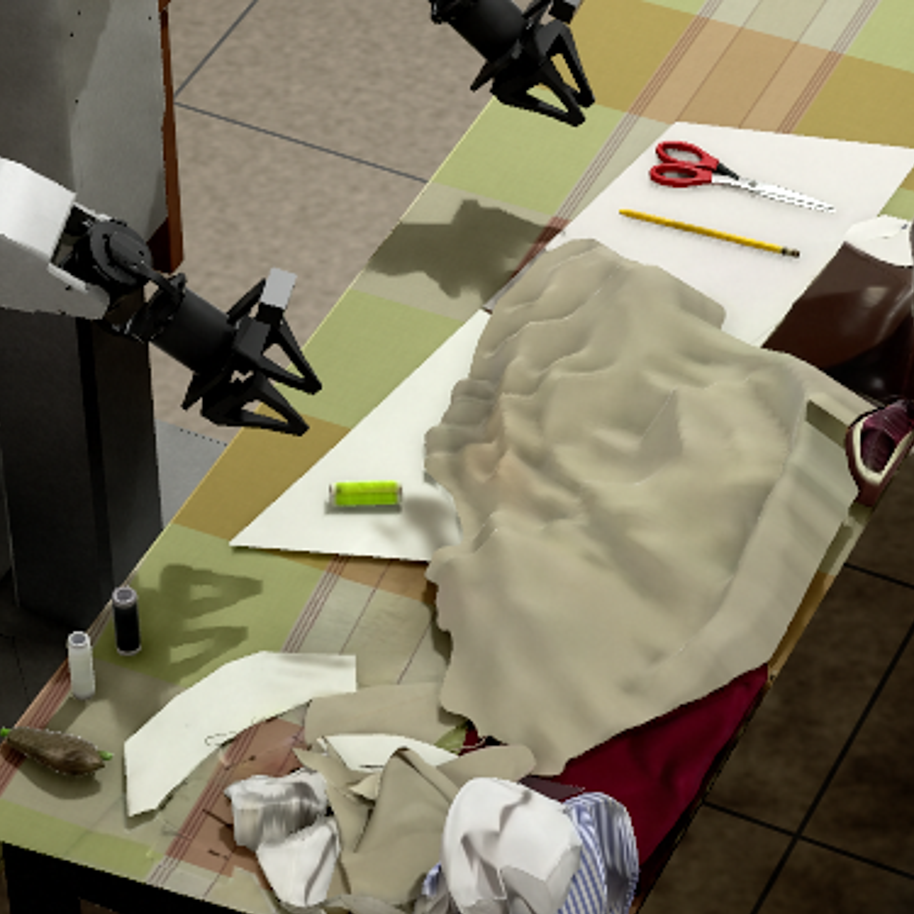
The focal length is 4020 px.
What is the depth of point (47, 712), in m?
3.40
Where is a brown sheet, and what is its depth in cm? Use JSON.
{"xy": [876, 318], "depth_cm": 373.6}
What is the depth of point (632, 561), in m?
3.48
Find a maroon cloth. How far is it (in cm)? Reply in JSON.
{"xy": [671, 747], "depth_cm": 335.0}
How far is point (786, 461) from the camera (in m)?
3.51
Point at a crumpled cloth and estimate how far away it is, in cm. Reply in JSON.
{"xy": [522, 846], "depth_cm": 312.4}
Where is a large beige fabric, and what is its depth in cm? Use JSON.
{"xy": [693, 566], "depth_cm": 347.8}
